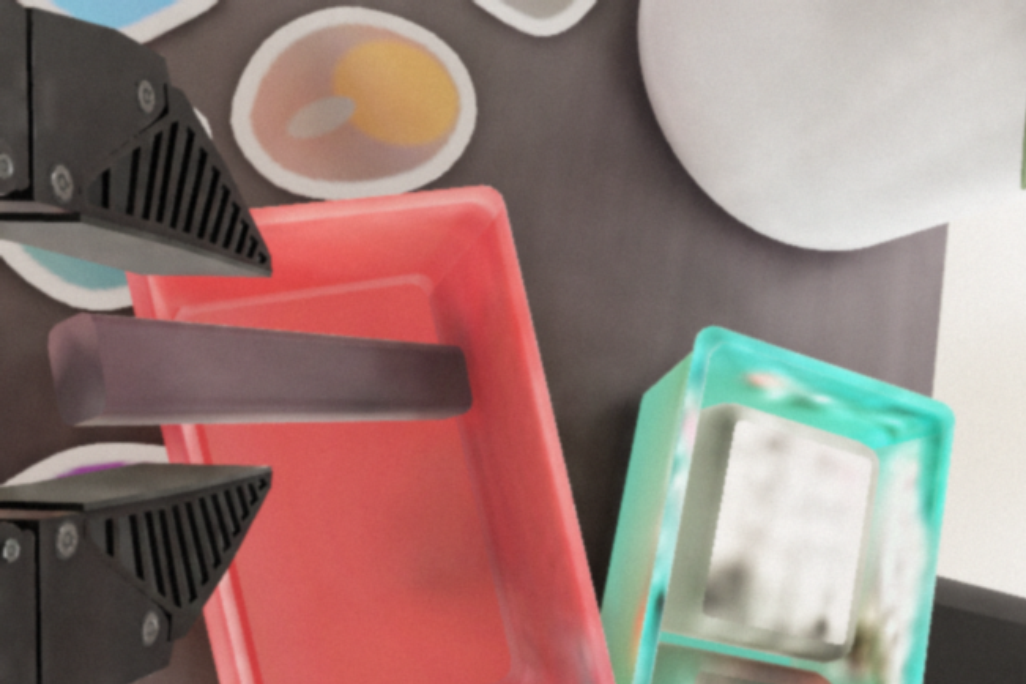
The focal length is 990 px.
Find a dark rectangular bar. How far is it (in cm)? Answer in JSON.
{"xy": [155, 353], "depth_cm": 20.1}
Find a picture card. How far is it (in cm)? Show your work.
Position in the image: (364, 118)
Edge pixels: (232, 103), (475, 103)
Span in pixels = 475 - 232 = 243 px
Real span ≈ 7.3 cm
Depth = focal length × real span / span in pixels = 990 × 7.3 / 243 = 29.7 cm
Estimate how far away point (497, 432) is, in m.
0.281
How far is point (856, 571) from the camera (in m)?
0.304
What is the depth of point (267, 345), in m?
0.227
